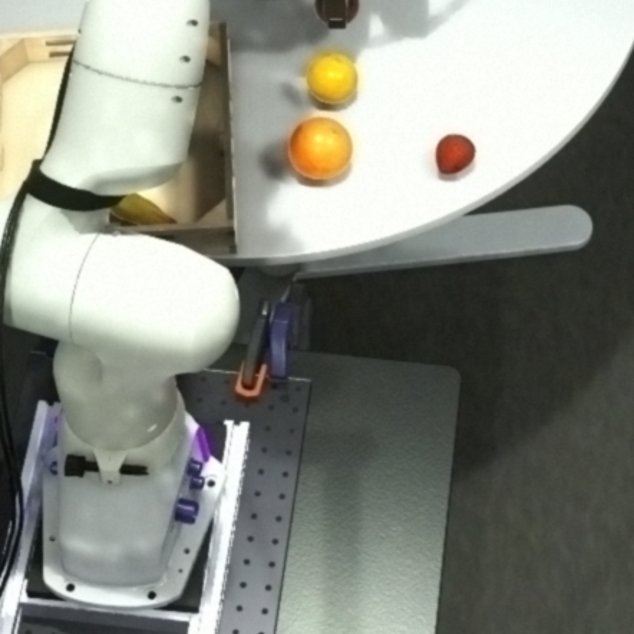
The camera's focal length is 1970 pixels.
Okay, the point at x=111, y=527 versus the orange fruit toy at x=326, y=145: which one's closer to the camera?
The point at x=111, y=527.
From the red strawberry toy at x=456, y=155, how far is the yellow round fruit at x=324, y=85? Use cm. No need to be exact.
18 cm.
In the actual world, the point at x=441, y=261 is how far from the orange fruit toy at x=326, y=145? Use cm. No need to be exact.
89 cm.
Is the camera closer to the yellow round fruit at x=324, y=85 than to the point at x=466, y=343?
Yes.
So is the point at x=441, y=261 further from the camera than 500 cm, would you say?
No.
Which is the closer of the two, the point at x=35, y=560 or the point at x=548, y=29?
The point at x=35, y=560.
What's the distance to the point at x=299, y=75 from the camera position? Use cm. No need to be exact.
234 cm.
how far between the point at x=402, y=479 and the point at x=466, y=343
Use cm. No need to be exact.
98 cm.
